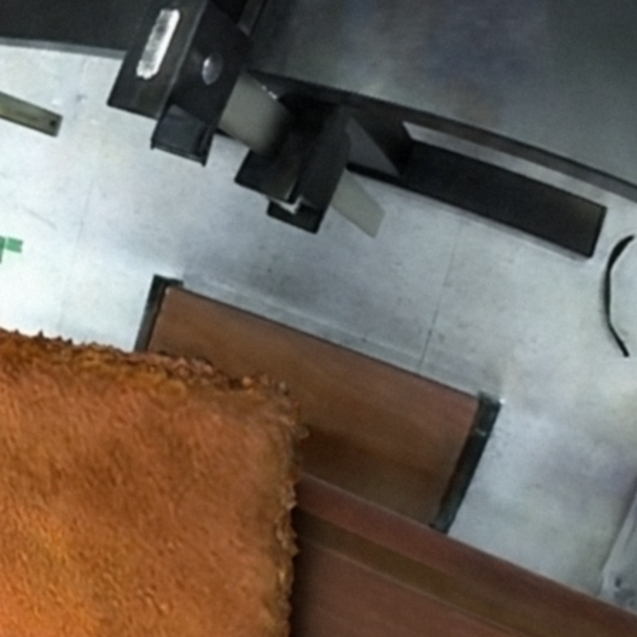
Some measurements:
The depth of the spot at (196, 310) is 900mm.
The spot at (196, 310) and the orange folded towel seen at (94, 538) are 782mm apart.
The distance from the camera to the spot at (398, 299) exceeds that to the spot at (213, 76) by 721mm.
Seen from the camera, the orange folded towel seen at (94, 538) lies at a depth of 131mm.
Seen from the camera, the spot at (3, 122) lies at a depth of 1068mm.
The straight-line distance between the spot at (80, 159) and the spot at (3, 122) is 224mm.
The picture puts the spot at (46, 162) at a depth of 1036mm.
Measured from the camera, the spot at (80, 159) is 1013mm away.
